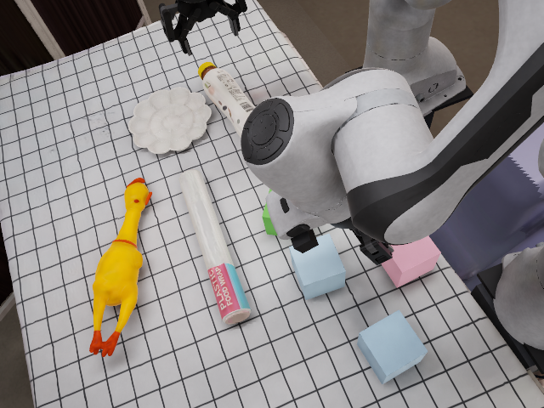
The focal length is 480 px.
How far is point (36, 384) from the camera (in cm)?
78.6
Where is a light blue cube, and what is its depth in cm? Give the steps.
Location: (403, 352)
Edge pixels: (376, 322), (406, 370)
Size in the image = sqrt((406 - 376)^2 + (370 - 322)^2) = 57 px
Real size: about 8.3 cm
Distance from the camera = focal length * real size / size in the image = 480 * 8.3 / 57 = 69.9 cm
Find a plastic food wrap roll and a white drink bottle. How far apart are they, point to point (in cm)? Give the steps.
Plastic food wrap roll: pixel (228, 298), depth: about 77.4 cm
White drink bottle: pixel (223, 86), depth: about 98.1 cm
Offset in the image plane: about 39.2 cm
Depth offset = 98.1 - 77.4 = 20.7 cm
Total distance = sqrt(offset in the image plane^2 + depth offset^2) = sqrt(39.2^2 + 20.7^2) = 44.3 cm
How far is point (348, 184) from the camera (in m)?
0.459
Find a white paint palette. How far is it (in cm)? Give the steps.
Location: (166, 131)
Edge pixels: (128, 127), (211, 113)
Size in the image = sqrt((211 - 128)^2 + (127 - 113)^2) = 84 px
Real size: about 18.0 cm
Distance from the camera = focal length * real size / size in the image = 480 * 18.0 / 84 = 102.9 cm
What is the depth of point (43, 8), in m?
1.446
